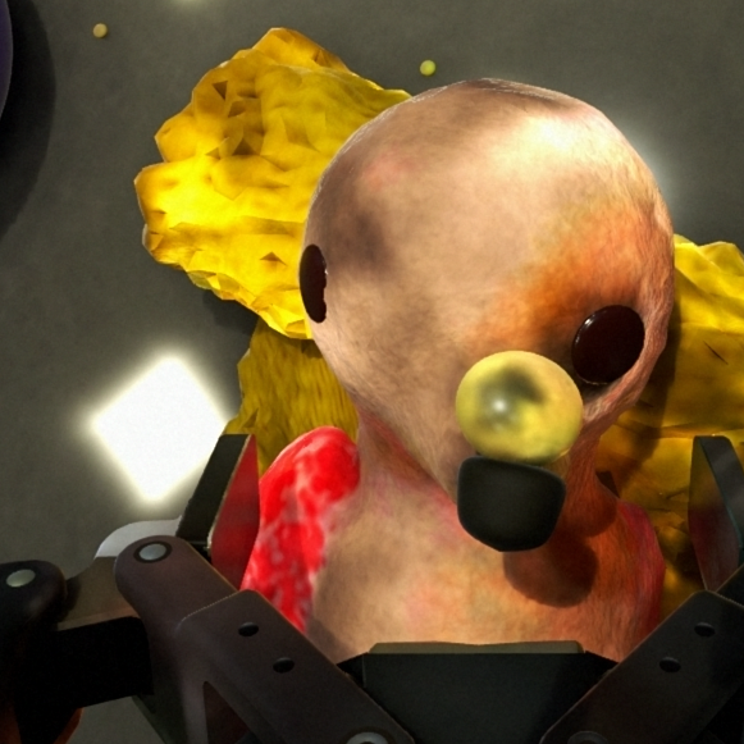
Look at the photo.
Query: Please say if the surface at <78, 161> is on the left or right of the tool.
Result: Left.
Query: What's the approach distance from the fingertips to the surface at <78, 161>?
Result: 13.7 centimetres.
